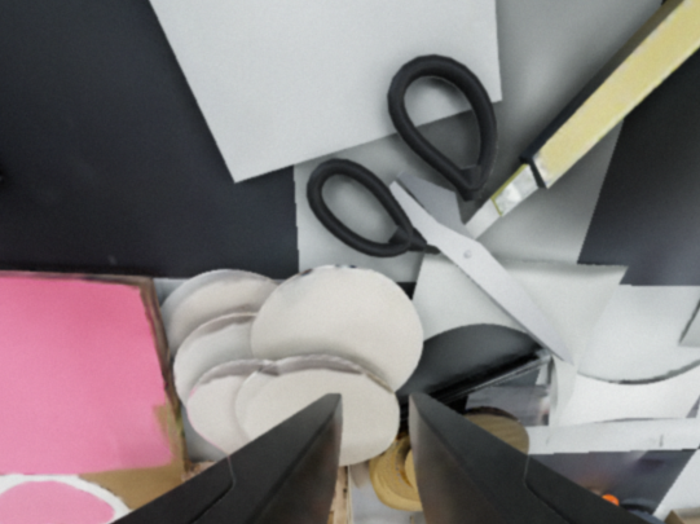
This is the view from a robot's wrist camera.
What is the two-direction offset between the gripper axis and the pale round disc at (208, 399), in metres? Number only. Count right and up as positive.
-0.078, -0.037

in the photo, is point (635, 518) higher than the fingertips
no

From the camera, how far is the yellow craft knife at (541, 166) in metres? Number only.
0.119

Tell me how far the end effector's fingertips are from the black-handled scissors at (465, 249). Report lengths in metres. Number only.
0.080

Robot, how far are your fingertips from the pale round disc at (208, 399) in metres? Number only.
0.102

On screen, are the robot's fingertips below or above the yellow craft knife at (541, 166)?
below

